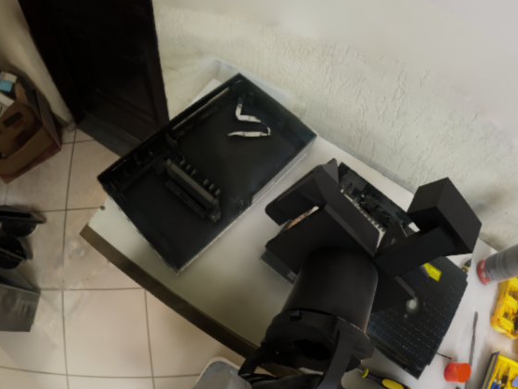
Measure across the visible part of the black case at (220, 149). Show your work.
Physical size ≈ 31.6 cm
Edge pixels: (134, 227), (276, 100)
Size in the image = √((276 - 134)² + (227 - 100)²) = 191 px
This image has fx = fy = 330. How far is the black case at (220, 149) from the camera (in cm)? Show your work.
Depth = focal length · physical size / size in the image = 330 · 31.6 / 191 = 54.6 cm
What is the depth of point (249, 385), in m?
0.134
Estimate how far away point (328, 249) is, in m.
0.210
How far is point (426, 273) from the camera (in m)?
0.222
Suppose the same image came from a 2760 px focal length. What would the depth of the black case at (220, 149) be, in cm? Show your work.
Depth = focal length · physical size / size in the image = 2760 · 31.6 / 191 = 456.6 cm
